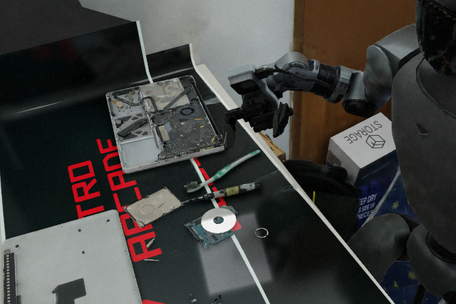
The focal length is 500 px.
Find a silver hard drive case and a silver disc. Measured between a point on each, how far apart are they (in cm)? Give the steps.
Silver hard drive case: pixel (147, 215), depth: about 95.0 cm
Silver disc: pixel (228, 224), depth: about 91.0 cm
Gap in the image plane: about 15.3 cm
Depth gap = 95.0 - 91.0 = 4.0 cm
Straight-line distance = sqrt(gap in the image plane^2 + depth gap^2) = sqrt(15.3^2 + 4.0^2) = 15.8 cm
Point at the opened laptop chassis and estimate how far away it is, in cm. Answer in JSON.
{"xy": [196, 123], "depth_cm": 112.0}
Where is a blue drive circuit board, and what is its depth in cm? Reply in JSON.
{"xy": [215, 239], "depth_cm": 88.7}
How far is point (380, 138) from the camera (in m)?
1.69
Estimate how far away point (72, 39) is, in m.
1.19
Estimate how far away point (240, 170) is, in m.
1.02
